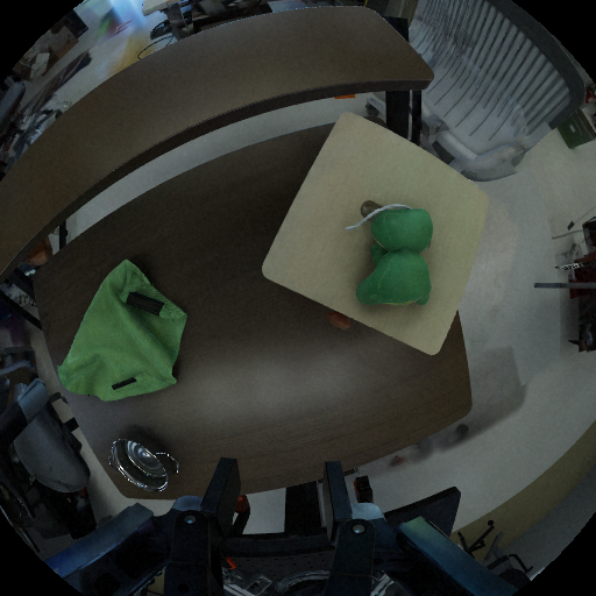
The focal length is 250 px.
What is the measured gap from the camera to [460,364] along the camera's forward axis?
0.284 meters

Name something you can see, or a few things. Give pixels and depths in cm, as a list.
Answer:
- green plush toy [402, 243]: 13.8 cm
- green towel [142, 336]: 25.5 cm
- silver pot [127, 452]: 28.4 cm

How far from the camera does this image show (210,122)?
14.8 centimetres

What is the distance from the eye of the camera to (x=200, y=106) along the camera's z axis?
143 millimetres

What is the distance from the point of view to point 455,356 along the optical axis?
28.4 cm

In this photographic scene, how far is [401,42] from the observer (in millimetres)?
142

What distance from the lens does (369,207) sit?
0.258m

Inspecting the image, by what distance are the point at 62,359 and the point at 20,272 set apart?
17.6 cm

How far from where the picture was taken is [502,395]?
102.7 cm

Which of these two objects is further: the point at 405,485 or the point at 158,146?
the point at 405,485

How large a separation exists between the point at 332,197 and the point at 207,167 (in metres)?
0.195

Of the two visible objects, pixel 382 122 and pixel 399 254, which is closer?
pixel 399 254

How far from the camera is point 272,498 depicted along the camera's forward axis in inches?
40.80

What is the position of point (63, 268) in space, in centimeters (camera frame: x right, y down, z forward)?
(-36.7, -4.6, 27.2)

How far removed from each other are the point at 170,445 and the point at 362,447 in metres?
0.267

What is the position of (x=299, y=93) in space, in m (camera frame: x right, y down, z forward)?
(0.001, -0.153, 0.146)

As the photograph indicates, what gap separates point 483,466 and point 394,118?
1.875 metres
